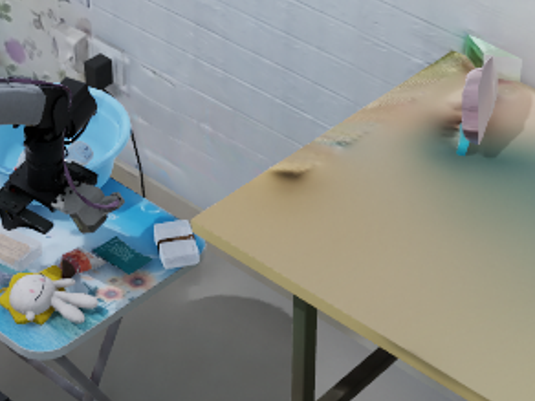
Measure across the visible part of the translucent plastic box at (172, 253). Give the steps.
True size ≈ 5.9 cm
Edges: (159, 256), (197, 250)
Size in pixels = √((197 - 159)² + (256 - 250)²) = 38 px
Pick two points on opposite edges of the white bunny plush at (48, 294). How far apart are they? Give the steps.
True size ≈ 12.9 cm
Edges: (0, 297), (85, 293)
Size in pixels = √((85 - 0)² + (297 - 293)²) = 85 px
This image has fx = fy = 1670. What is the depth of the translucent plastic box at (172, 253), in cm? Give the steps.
Distance from the camera = focal length × true size / size in pixels = 1670 × 5.9 / 38 = 259.3 cm
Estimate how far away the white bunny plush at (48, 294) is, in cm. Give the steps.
Distance from the camera = focal length × true size / size in pixels = 1670 × 12.9 / 85 = 253.4 cm
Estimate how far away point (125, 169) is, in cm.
350.7
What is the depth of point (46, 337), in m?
2.44
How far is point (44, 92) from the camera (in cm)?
230.6
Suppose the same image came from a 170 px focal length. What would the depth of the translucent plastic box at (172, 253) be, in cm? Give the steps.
Distance from the camera = focal length × true size / size in pixels = 170 × 5.9 / 38 = 26.4 cm
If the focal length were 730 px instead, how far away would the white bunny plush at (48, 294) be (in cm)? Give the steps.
Distance from the camera = focal length × true size / size in pixels = 730 × 12.9 / 85 = 110.8 cm
